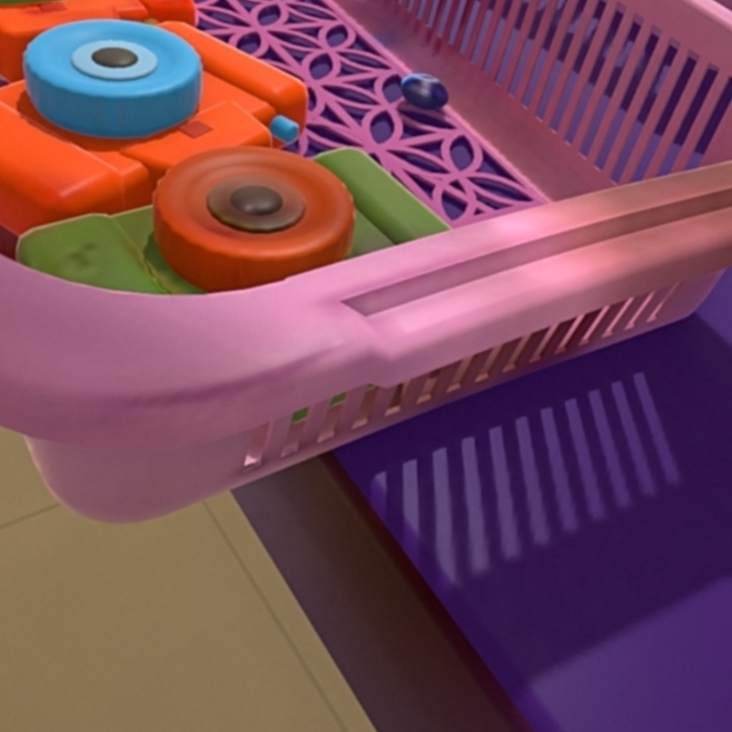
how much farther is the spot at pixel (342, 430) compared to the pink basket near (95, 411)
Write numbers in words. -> five centimetres
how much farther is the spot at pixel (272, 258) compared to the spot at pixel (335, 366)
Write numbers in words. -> four centimetres
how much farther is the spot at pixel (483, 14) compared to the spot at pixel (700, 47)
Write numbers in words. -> five centimetres
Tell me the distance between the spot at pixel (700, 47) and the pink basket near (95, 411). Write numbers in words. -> twelve centimetres
